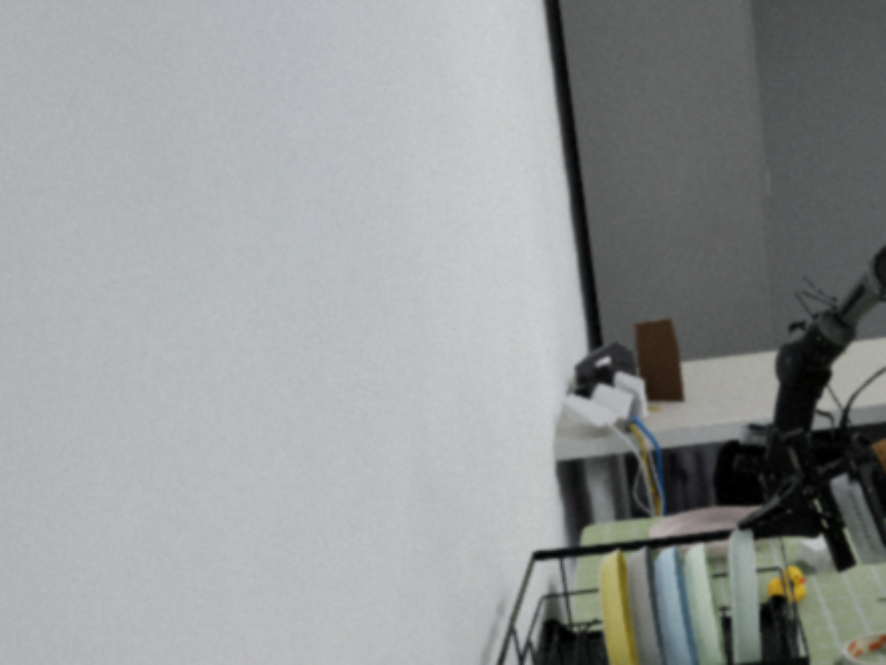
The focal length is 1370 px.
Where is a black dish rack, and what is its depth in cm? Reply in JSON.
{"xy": [553, 553], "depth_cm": 161.4}
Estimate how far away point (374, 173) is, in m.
1.157
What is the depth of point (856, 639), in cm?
152.2
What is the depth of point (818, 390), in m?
1.922
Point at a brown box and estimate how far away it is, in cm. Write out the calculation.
Position in the image: (663, 386)
Edge pixels: (653, 319), (663, 401)
Apparent size = √((663 − 653)² + (401 − 319)²) = 83 px
Physical size ≈ 15.3 cm
Depth = focal length × physical size / apparent size = 1370 × 15.3 / 83 = 252.5 cm
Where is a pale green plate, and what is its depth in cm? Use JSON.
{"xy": [748, 595], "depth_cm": 126.7}
